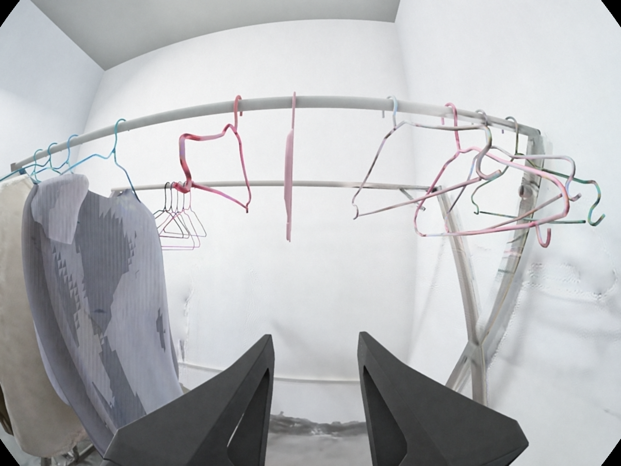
distance from the grey long sleeved garment at [87, 280] to the spot at [97, 402] - 18 centimeters
the spot at [292, 119] to the pale hanger at [486, 177] dist - 27 centimeters
the grey long sleeved garment at [87, 280] z distance from camera - 28 centimeters
the spot at [292, 119] distance to camera - 35 centimeters
Euclidean the pink clothes hanger at [288, 155]–the spot at [496, 118] - 43 centimeters
the spot at [32, 245] distance from the metal clothes rack at [508, 271] - 84 centimeters
